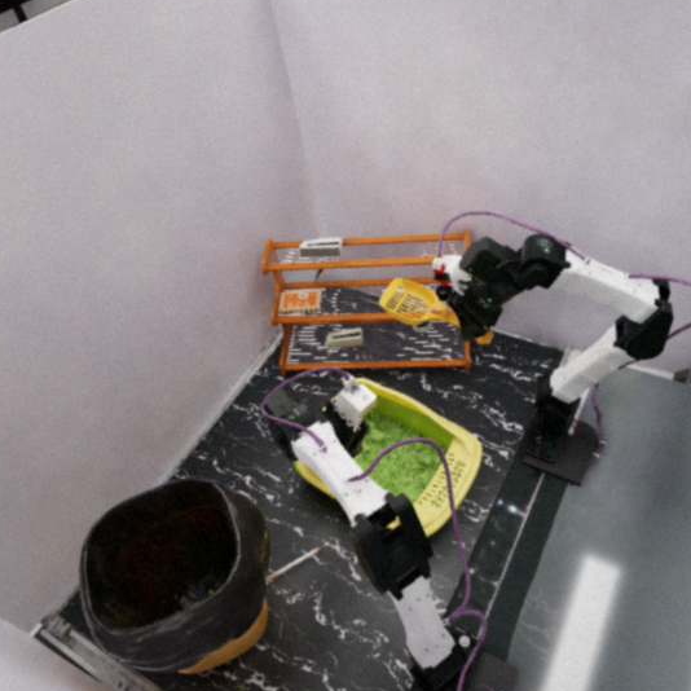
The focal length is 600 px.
1. depth of the litter scoop located at [413, 287]
In feet, please.
4.3 ft
2. What is the distance between the lined trash container located at [188, 535] and the orange booklet located at [302, 299], measured point to point? In feet, please.
2.1 ft
3. depth check: the lined trash container located at [188, 535] vs the orange booklet located at [302, 299], which is farther
The orange booklet
4. Report the depth value at point [197, 64]. In feet, please.
3.9 ft
5. Point [190, 417] — depth? In feet, please.
4.9 ft
6. the depth at point [330, 193]? In feet, please.
5.4 ft
